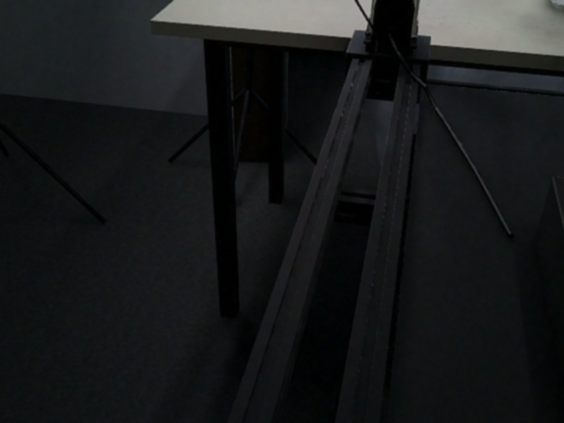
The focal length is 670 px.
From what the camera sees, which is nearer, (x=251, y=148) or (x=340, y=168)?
(x=340, y=168)

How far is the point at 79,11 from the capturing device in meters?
2.413

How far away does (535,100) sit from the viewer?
94.5cm

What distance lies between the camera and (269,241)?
1884mm

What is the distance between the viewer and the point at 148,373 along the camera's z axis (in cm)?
147.8

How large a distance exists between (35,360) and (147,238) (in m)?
0.495

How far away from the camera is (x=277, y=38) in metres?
1.129

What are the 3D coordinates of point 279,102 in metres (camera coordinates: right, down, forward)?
(-0.007, -0.303, 1.847)

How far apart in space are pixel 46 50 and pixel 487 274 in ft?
7.532

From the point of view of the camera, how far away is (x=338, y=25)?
114.8cm

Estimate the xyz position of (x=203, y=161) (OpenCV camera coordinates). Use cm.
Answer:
(-26.7, -17.1, 225.5)

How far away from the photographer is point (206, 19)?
3.839 ft

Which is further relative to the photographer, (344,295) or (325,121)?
(325,121)

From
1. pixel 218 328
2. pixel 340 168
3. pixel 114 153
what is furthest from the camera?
pixel 114 153

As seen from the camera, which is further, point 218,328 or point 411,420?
point 218,328

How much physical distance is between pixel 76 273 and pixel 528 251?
1.362 m

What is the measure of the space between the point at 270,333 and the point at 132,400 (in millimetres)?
991

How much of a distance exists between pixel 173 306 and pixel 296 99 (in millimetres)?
1267

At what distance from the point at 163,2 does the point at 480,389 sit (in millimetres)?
2092

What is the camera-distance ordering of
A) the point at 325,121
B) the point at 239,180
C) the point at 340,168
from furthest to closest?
the point at 325,121
the point at 239,180
the point at 340,168

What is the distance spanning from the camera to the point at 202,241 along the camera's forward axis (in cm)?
188.1

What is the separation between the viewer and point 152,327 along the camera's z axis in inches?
62.86

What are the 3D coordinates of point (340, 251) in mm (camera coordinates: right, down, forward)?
(162, 110, 1848)
